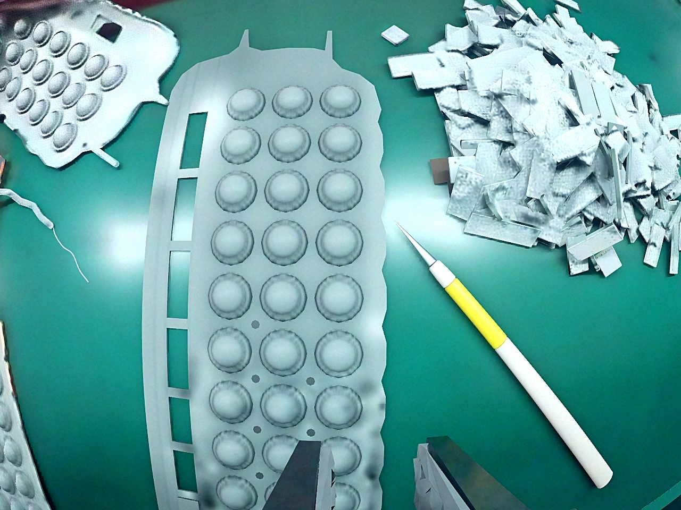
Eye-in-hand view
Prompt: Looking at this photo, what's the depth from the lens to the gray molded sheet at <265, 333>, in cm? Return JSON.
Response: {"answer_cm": 14.0}

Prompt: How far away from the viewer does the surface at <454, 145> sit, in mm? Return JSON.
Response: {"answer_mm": 148}

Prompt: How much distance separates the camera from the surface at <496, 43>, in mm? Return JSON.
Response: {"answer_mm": 151}

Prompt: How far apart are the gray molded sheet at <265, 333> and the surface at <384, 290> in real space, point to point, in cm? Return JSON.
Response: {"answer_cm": 5.3}

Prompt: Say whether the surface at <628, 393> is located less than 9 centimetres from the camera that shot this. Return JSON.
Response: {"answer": false}

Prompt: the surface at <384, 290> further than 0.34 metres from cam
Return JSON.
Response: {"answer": false}

